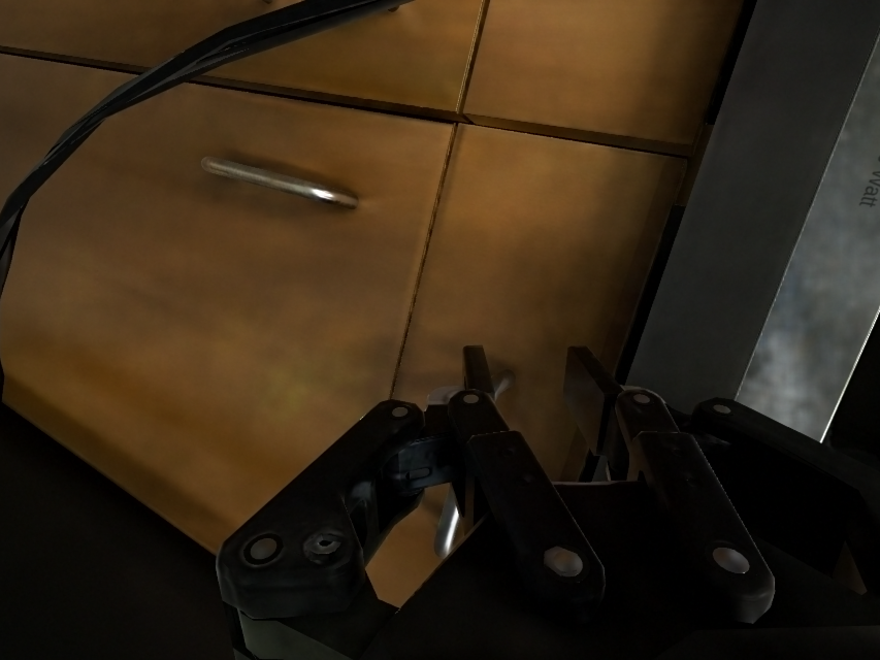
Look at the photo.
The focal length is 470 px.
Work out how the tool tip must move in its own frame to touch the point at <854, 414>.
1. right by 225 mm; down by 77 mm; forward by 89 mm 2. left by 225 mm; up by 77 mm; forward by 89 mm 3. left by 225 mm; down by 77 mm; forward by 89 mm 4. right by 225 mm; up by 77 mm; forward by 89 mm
1
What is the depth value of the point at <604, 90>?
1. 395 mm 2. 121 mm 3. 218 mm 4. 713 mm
3
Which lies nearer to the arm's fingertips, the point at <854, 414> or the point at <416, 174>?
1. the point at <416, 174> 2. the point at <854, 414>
1
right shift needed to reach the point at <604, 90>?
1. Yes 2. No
1
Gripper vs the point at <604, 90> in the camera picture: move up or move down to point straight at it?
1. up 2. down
1
